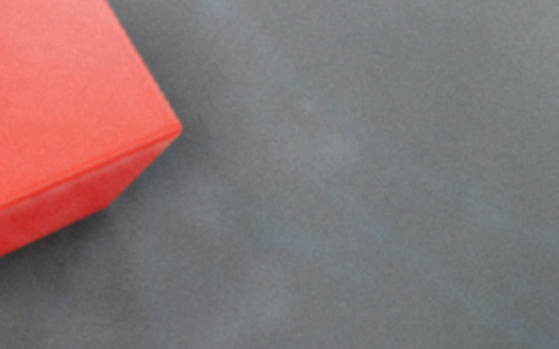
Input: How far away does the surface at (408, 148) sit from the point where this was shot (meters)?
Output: 0.188 m.
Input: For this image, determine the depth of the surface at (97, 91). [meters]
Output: 0.117 m.
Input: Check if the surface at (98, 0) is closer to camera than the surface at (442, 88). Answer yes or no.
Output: Yes.
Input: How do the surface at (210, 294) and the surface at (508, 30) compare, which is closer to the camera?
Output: The surface at (210, 294).
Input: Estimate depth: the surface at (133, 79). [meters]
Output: 0.121 m.
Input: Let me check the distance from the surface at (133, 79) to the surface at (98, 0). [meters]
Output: 0.013 m.
